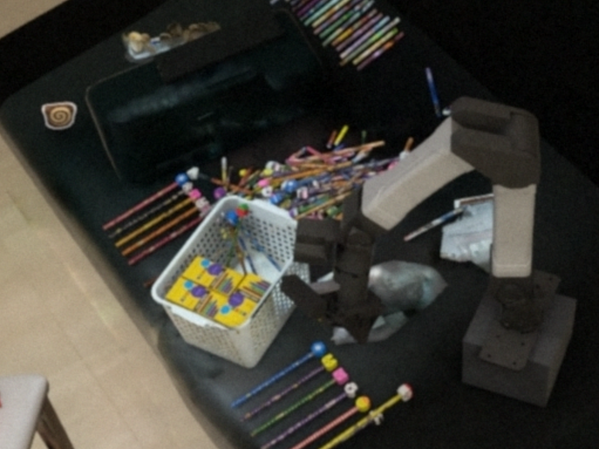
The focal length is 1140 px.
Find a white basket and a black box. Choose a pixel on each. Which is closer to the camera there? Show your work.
White basket: at (246, 340), depth ≈ 193.7 cm
Black box: at (204, 122), depth ≈ 224.6 cm
Compare the depths: 193.7 < 224.6
Closer to the camera: white basket
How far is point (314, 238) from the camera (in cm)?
169.2
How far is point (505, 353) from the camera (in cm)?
177.5
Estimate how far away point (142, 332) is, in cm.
225.2
